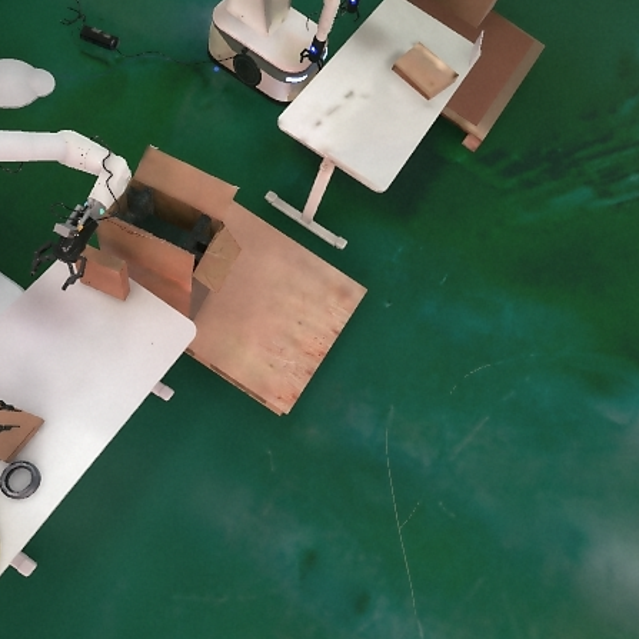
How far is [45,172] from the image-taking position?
119.00 inches

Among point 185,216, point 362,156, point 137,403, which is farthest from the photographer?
point 362,156

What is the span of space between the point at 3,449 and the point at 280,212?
196.0cm

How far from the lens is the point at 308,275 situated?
2.983 m

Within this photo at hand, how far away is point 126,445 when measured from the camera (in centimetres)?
261.5

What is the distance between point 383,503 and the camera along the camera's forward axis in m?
2.800

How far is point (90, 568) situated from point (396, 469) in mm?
1468

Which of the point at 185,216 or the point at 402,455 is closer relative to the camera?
the point at 185,216

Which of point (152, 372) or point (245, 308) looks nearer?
point (152, 372)

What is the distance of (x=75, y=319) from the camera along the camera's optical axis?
2076 millimetres

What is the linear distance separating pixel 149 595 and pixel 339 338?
1.508 metres

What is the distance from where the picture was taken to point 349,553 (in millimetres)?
2675

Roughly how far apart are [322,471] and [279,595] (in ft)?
1.903

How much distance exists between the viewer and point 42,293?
2.082 m

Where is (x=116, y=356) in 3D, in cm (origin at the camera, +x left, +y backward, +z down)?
(73.9, -206.3, 13.5)

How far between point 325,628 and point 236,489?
0.717 metres

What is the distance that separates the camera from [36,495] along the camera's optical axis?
1.836 metres

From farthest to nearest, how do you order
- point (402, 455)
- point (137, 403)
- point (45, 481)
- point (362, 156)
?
1. point (402, 455)
2. point (362, 156)
3. point (137, 403)
4. point (45, 481)

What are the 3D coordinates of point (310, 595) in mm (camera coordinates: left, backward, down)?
(39, -2569, 1238)

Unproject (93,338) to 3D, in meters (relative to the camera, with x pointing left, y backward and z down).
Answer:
(0.825, -2.068, 0.067)

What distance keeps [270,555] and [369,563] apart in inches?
18.44

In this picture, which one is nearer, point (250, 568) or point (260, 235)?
point (250, 568)

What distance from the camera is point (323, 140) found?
2.708 metres
